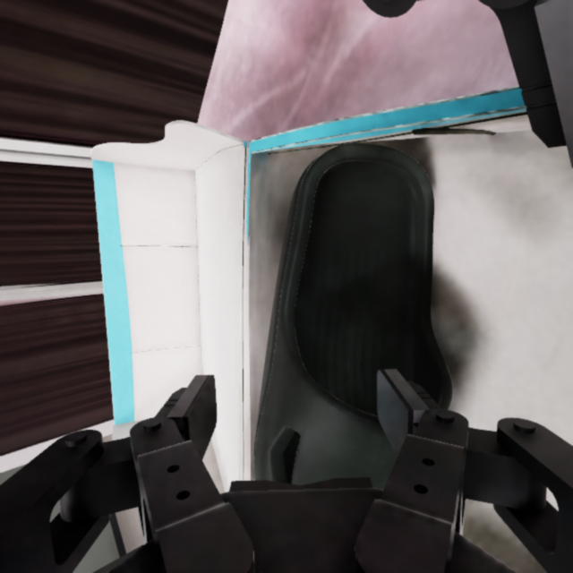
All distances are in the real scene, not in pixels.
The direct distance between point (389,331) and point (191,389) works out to 146 mm.
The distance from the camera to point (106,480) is 94 mm.
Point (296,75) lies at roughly 306 mm from the camera.
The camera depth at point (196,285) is 406 mm.
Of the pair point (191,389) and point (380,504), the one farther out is point (191,389).
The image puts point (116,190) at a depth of 358 mm.
